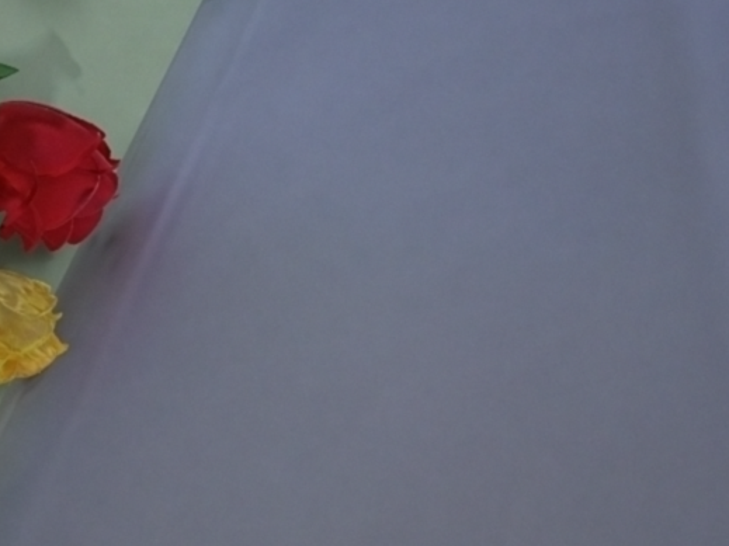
How far is pixel (2,284) from me, looking through this camera in inches? Round it. 8 inches
How far is pixel (68,148) from me, looking through this camera in inches? Round it. 9 inches
How far is pixel (10,129) from me, looking through this camera in inches? Round it. 9 inches
How far is pixel (77,128) from me, looking through this camera in inches? Round it. 10 inches
How far is pixel (0,365) from me, looking through this camera in inches? Round it. 8 inches
